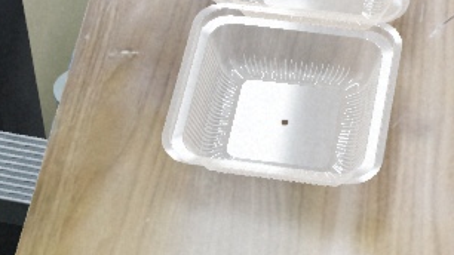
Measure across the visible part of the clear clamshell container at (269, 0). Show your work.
Real size ≈ 14.7 cm
Edge pixels: (203, 8), (401, 41)
Size in pixels = sqrt((401 - 203)^2 + (41 - 8)^2) = 201 px
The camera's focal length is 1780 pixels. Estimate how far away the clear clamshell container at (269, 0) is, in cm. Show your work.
Distance = focal length * real size / size in pixels = 1780 * 14.7 / 201 = 130.2 cm
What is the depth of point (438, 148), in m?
1.258
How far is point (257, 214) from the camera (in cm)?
122.8
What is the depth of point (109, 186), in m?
1.252
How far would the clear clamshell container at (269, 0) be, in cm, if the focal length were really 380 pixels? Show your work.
Distance = focal length * real size / size in pixels = 380 * 14.7 / 201 = 27.8 cm
